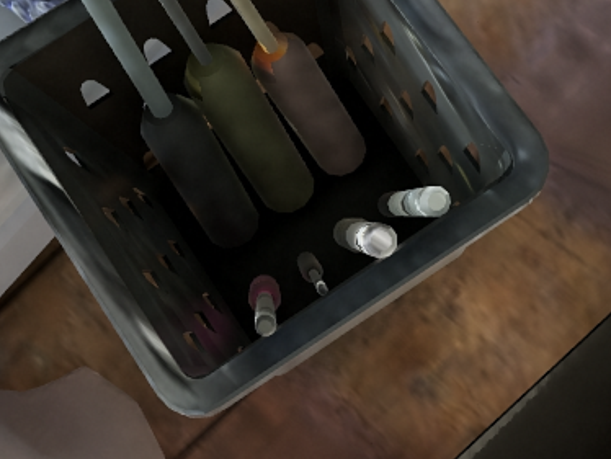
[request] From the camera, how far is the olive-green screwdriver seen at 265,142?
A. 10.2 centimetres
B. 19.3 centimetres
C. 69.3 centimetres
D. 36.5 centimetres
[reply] D
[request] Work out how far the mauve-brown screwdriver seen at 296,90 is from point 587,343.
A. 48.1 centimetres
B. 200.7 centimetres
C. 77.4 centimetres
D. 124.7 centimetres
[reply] C
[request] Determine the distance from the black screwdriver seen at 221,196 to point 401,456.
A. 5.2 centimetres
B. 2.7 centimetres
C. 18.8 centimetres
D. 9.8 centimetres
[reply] D
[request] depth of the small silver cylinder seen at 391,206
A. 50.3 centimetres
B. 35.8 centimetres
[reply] B
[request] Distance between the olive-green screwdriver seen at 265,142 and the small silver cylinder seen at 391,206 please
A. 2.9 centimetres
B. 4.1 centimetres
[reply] B
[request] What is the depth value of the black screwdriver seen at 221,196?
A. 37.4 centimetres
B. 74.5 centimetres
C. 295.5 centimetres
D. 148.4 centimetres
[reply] A
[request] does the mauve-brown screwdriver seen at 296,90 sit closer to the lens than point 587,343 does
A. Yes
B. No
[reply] A
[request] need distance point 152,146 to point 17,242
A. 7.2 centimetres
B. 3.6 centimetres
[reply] A
